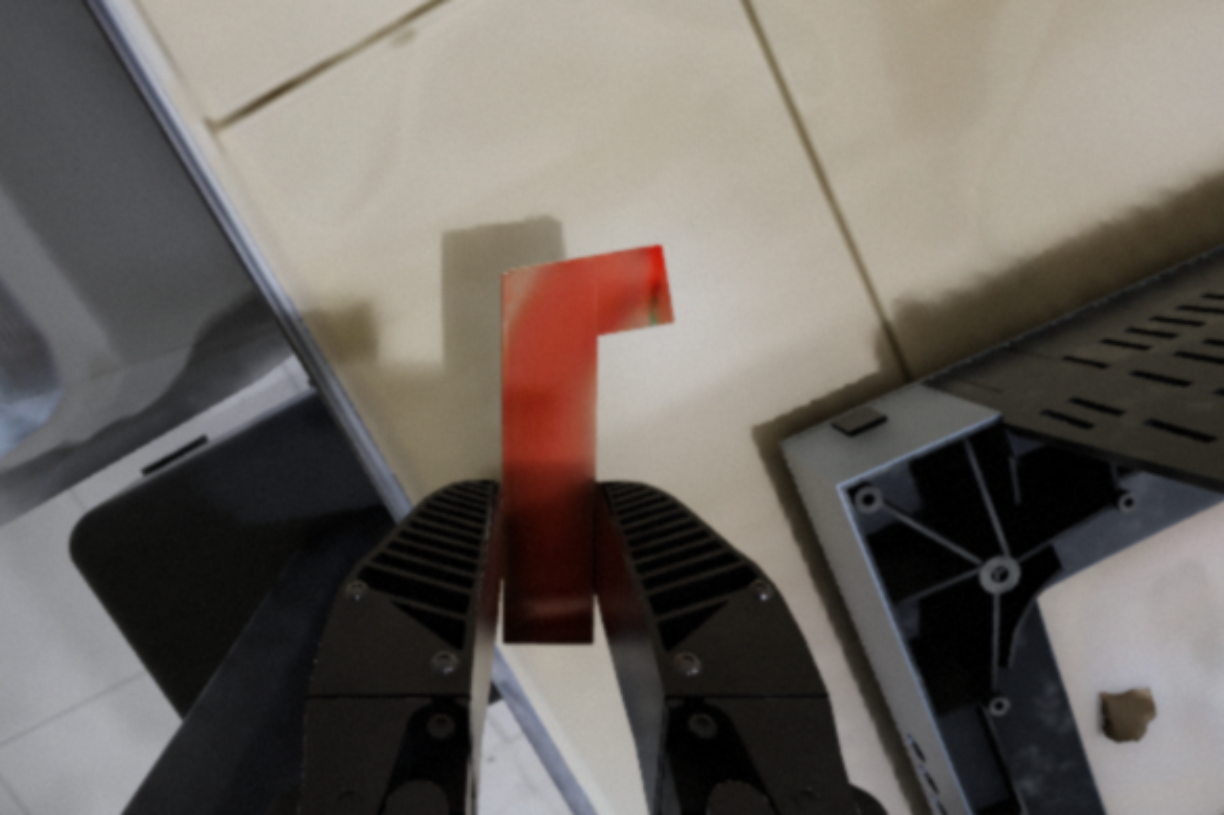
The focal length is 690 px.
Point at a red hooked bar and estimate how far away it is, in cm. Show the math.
Location: (564, 302)
Edge pixels: (587, 256), (587, 645)
Apparent size = 645 - 256 = 389 px
True size ≈ 8.4 cm
Distance = focal length · true size / apparent size = 690 · 8.4 / 389 = 14.9 cm
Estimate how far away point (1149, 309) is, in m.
0.202
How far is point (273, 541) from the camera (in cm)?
83.8
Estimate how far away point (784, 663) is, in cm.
9.7
